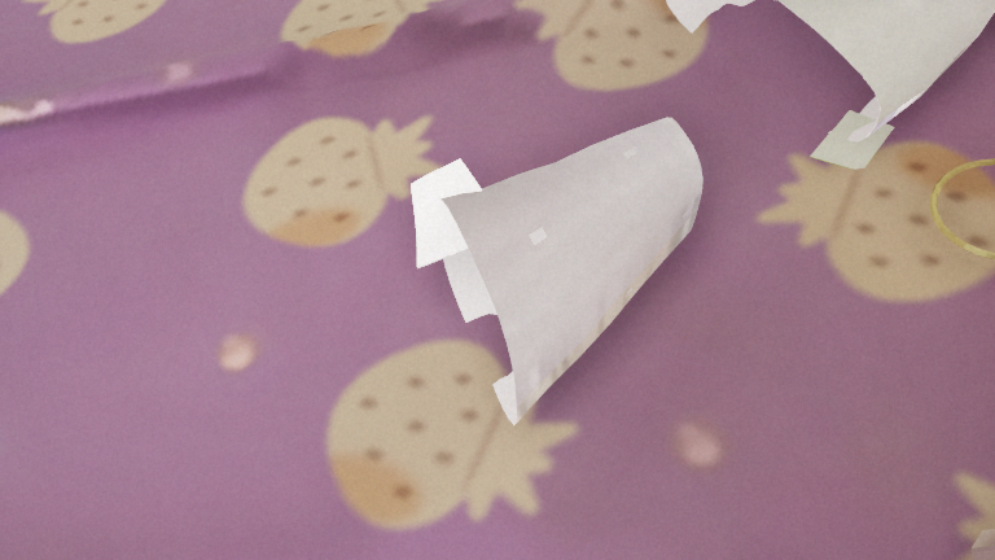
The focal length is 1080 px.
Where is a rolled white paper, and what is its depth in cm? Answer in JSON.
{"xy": [530, 263], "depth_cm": 18.8}
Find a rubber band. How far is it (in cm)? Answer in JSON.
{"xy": [990, 256], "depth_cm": 20.3}
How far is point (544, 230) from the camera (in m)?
0.193
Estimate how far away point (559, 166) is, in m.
0.205
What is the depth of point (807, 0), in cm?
22.9
